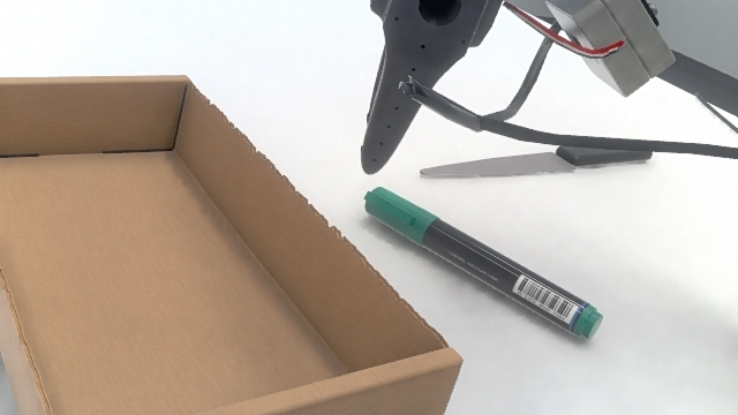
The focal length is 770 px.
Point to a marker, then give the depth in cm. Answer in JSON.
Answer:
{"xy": [580, 315], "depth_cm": 35.2}

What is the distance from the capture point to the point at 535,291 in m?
0.363

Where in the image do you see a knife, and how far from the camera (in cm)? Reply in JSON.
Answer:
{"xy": [547, 160], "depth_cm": 54.7}

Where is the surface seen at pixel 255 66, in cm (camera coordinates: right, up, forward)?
(-8.9, 11.1, 60.5)

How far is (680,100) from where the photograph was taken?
782 mm

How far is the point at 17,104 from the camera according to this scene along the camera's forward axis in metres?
0.378

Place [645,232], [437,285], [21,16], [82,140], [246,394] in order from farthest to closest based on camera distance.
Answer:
[21,16] → [645,232] → [82,140] → [437,285] → [246,394]

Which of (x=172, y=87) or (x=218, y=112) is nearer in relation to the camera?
(x=218, y=112)

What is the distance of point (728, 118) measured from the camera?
76.1 cm

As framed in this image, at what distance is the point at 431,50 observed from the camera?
0.909ft

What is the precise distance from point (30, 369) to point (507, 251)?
0.269 m

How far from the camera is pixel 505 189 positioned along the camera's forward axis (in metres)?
0.494

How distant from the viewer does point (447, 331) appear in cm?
34.3

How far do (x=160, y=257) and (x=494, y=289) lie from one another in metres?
0.161

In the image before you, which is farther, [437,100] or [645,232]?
[645,232]

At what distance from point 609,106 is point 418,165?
291 mm

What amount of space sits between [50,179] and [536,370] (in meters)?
0.249

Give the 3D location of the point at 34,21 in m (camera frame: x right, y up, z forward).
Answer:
(-0.257, 0.143, 0.590)

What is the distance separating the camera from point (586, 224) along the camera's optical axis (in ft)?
1.552
